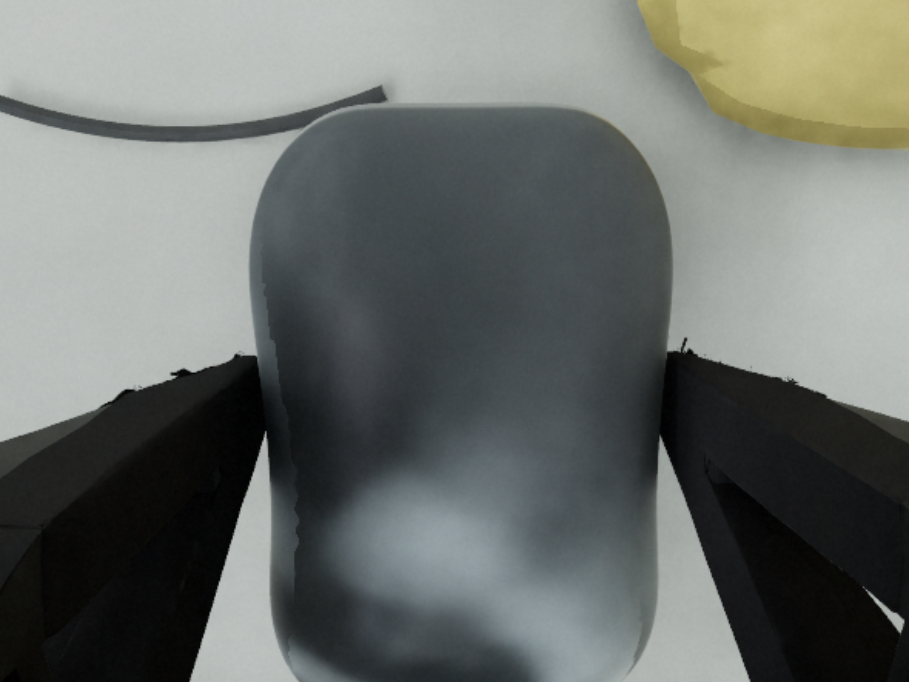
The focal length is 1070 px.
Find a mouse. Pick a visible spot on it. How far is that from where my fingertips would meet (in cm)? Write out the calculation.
Where the fingertips would meet: at (462, 383), depth ≈ 16.1 cm
Mouse: at (446, 264), depth ≈ 14.0 cm
Forward = object depth - fingertip depth = 14.0 - 16.1 = -2.1 cm
Right of the fingertips ≈ -0.2 cm
Down from the fingertips ≈ -1.8 cm
Distance = √(forward² + right² + down²) = √((-2.1)² + (-0.2)² + (-1.8)²) = 2.8 cm
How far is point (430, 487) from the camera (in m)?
0.139
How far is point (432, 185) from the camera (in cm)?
14.3
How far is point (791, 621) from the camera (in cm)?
12.6
